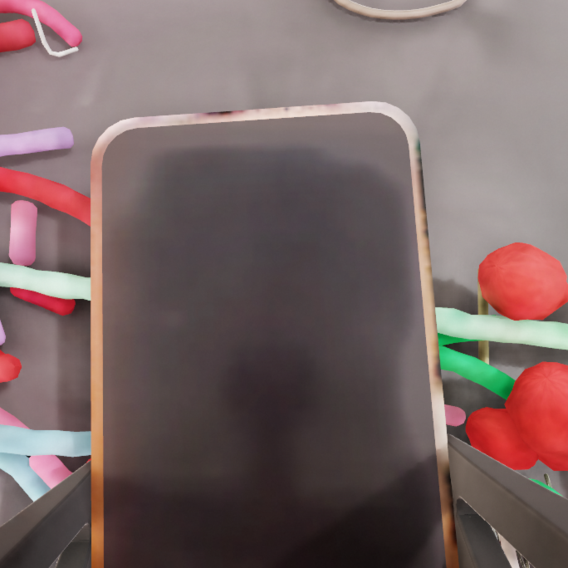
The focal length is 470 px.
The camera is separated from the point at (314, 468) by 4 inches.
The camera is separated from the phone at (227, 355) by 4 inches.
The camera is separated from the long light green pipe cleaner at (559, 333) by 5 inches.
The camera is separated from the point at (446, 321) by 5 inches.
The camera is separated from the point at (3, 475) by 5 inches.
The camera is separated from the point at (159, 561) by 4 inches.
The estimated depth of the point at (100, 294) from the camera is 4 inches.
